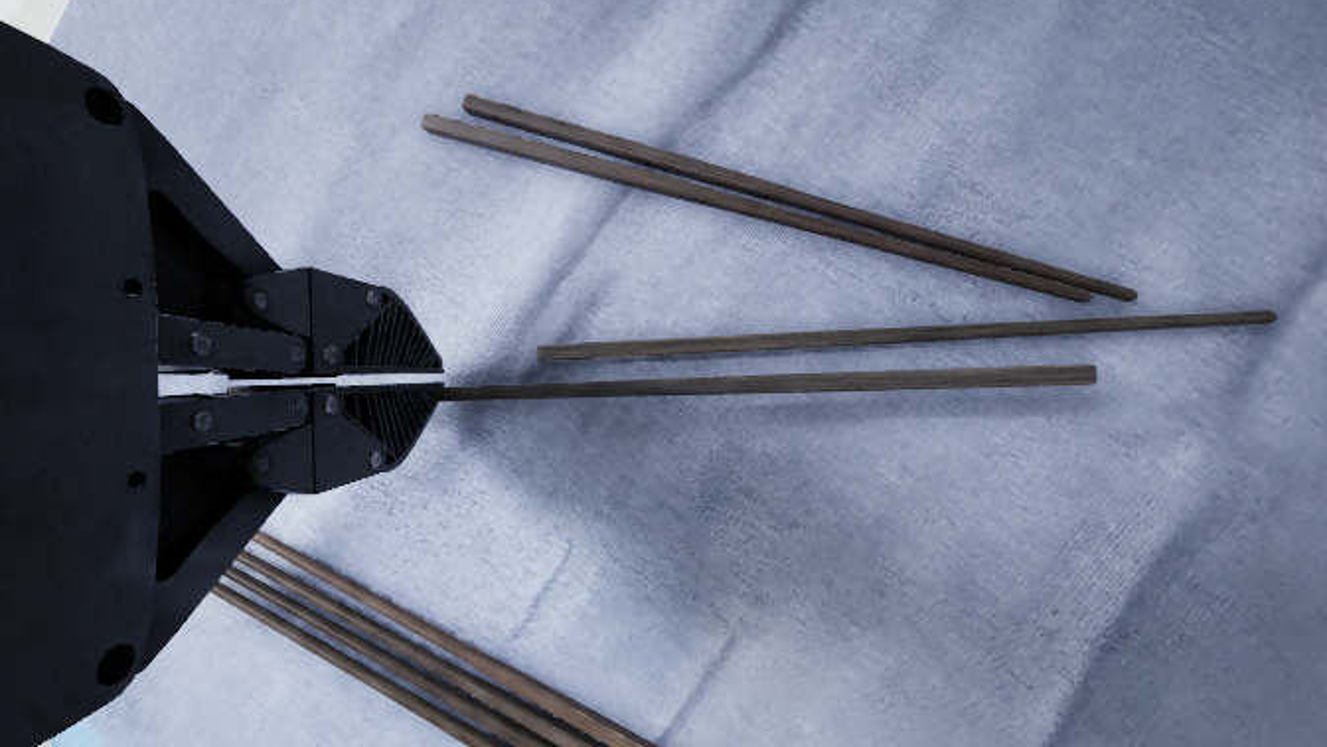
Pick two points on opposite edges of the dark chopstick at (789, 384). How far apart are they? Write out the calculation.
Physical span ≈ 20.4 cm
Edge pixels: (434, 396), (1095, 374)
Span in pixels = √((1095 - 434)² + (396 - 374)²) = 661 px
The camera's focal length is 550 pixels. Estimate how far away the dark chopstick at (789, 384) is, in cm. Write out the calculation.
Distance = focal length × physical span / span in pixels = 550 × 20.4 / 661 = 17.0 cm
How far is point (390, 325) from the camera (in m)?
0.160
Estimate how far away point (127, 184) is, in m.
0.069
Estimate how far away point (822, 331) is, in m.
0.196
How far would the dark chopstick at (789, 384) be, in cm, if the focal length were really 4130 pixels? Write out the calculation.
Distance = focal length × physical span / span in pixels = 4130 × 20.4 / 661 = 127.5 cm
